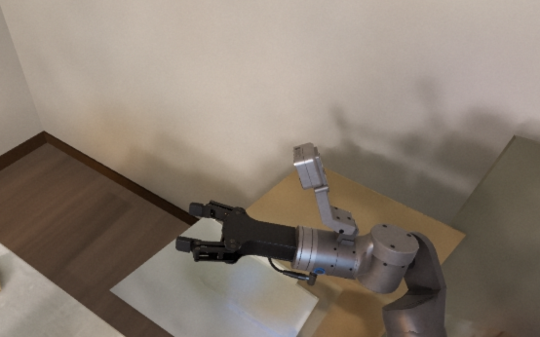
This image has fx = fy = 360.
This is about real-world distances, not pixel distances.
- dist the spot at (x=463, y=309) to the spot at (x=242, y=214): 70.7 centimetres
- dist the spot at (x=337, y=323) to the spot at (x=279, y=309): 17.4 centimetres
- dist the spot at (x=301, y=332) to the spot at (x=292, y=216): 40.9 centimetres
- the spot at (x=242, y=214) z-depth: 48.7 centimetres
